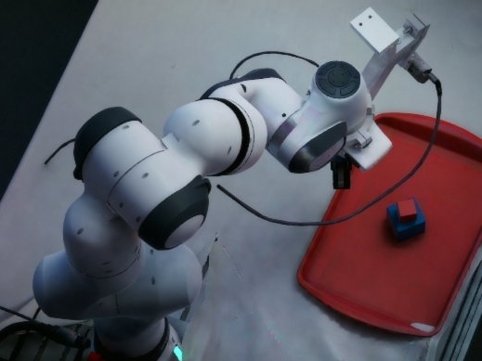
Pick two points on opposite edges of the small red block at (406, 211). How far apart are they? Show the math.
Physical size ≈ 3.8 cm
Edge pixels: (404, 199), (408, 221)
Apparent size = √((408 − 404)² + (221 − 199)²) = 22 px
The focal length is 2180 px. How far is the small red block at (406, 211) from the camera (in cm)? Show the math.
Distance = focal length × physical size ÷ apparent size = 2180 × 3.8 ÷ 22 = 376.5 cm
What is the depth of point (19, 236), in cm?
374.3
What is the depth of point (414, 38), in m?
3.34
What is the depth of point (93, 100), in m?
3.84
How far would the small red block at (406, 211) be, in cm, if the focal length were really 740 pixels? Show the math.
Distance = focal length × physical size ÷ apparent size = 740 × 3.8 ÷ 22 = 127.8 cm
